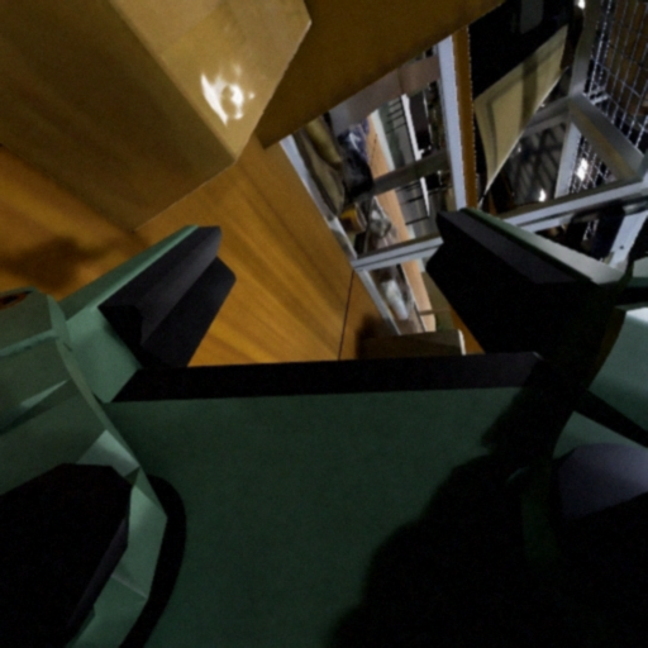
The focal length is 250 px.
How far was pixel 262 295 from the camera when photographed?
42.6 cm

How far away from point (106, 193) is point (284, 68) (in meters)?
0.21

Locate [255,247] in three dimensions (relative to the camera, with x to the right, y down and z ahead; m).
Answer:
(-0.119, -0.132, 0.424)

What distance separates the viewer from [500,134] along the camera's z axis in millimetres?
489

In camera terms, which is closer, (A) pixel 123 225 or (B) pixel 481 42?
(A) pixel 123 225

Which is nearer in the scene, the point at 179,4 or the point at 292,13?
the point at 179,4

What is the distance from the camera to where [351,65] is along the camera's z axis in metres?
0.35

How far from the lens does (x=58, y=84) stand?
151 millimetres

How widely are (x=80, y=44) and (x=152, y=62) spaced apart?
0.04 metres

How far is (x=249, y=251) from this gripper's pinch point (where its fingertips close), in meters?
0.35

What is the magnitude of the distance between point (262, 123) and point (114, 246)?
355mm

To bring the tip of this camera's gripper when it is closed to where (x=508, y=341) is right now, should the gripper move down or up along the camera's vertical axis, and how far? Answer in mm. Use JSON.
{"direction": "down", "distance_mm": 40}

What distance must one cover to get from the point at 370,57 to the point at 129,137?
0.35 metres

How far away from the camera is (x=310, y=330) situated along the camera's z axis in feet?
1.77

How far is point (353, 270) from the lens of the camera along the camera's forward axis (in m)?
0.80

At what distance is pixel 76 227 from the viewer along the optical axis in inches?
8.96

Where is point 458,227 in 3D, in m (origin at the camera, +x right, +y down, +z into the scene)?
(0.038, -0.028, 0.070)

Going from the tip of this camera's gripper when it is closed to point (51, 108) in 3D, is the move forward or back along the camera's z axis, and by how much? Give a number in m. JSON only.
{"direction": "forward", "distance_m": 0.063}

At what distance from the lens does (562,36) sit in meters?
0.45

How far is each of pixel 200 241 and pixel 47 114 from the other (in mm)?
214

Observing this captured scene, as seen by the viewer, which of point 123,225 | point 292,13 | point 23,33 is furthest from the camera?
point 292,13

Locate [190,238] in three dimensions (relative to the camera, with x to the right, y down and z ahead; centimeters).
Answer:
(-4.1, -2.7, 7.6)

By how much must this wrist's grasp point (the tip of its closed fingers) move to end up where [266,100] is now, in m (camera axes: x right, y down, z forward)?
(-0.053, -0.162, 0.117)

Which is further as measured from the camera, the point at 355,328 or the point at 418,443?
the point at 355,328

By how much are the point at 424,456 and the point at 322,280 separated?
60.3cm

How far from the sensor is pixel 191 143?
0.559 ft

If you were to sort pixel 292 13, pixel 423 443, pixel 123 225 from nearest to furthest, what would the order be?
pixel 423 443
pixel 123 225
pixel 292 13
